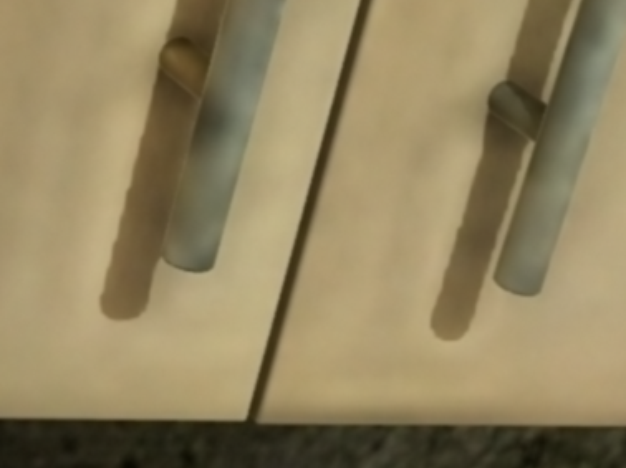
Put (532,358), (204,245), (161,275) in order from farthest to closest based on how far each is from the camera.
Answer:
1. (532,358)
2. (161,275)
3. (204,245)

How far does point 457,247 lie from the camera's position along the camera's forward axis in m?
0.64

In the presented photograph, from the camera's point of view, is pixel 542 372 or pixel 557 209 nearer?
pixel 557 209

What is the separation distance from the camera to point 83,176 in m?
0.58

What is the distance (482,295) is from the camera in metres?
0.66

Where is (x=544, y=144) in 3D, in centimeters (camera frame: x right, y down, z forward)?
(5.3, -2.1, 60.8)

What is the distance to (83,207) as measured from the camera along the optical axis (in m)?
0.59

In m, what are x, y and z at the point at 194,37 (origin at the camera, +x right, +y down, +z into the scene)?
(-0.026, -0.043, 0.582)

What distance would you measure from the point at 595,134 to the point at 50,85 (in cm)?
15.1

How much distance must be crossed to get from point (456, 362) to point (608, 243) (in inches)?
1.97

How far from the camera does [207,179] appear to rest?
0.56m

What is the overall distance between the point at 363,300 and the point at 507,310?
0.04m

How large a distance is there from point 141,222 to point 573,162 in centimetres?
10.1

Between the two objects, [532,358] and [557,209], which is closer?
[557,209]

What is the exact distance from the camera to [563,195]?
0.61m

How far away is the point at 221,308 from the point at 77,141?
6.2cm

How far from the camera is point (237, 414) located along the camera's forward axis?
2.075 feet

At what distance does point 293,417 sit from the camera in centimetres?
64.1

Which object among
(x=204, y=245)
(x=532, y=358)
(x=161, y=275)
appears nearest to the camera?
(x=204, y=245)

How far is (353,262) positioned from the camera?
2.068 feet

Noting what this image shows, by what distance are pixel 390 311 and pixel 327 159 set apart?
48mm

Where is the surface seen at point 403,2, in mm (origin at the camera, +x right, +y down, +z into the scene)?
(21, -53, 606)
